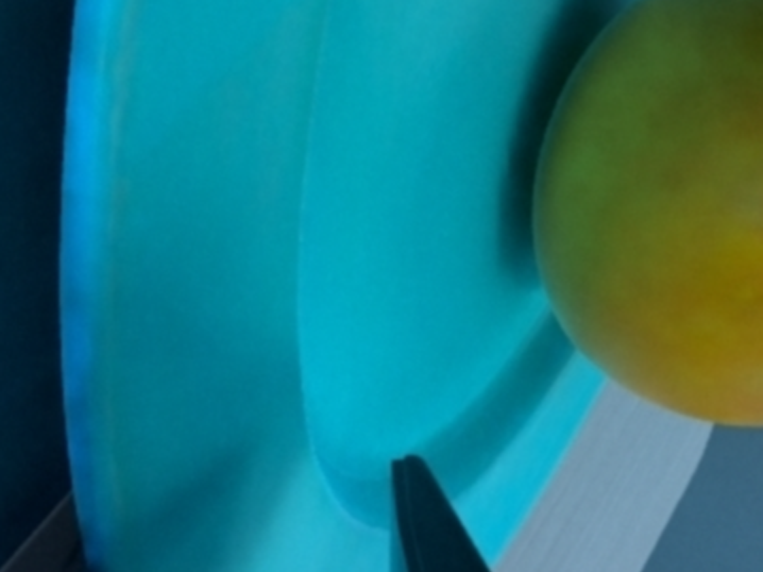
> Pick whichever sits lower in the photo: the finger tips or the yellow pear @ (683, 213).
The finger tips.
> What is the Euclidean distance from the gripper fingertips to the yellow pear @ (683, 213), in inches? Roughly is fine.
3 in.
